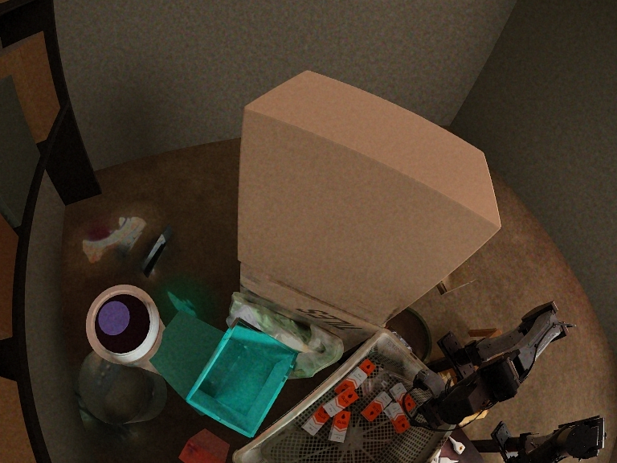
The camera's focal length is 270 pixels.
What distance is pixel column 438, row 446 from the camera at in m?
0.464m.

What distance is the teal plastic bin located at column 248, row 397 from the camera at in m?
0.576m.

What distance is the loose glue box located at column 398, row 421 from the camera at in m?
0.613m.

